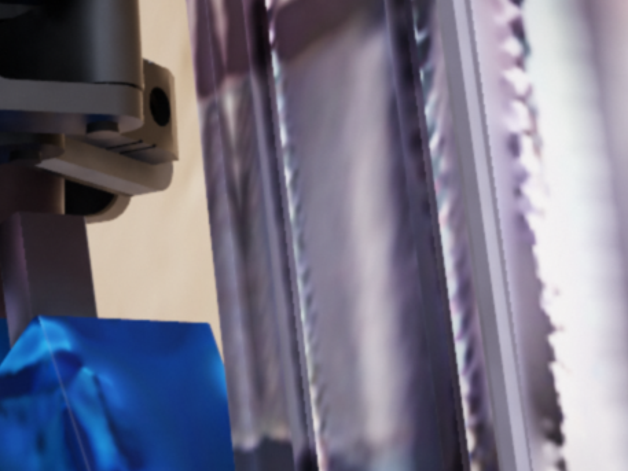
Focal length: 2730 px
Estimate how far the point at [271, 153] lies from the point at [591, 435] in the physical scene. Report lengths in centimeters. 6.5
In this image, which is closer: the point at [270, 275] or the point at [44, 210]? point at [270, 275]
Depth reading at the point at [444, 62]? Report lengths in centimeters. 31.1
From the point at [270, 275], how far is the point at [44, 210]? Report lengths in centimeters. 10.3
What is the direct line distance between the point at [467, 133] and the point at [444, 62]? Report lengths in centimeters. 1.4
What depth would a depth sensor at the camera report for the point at [271, 153]? Report lengths in centimeters. 33.9
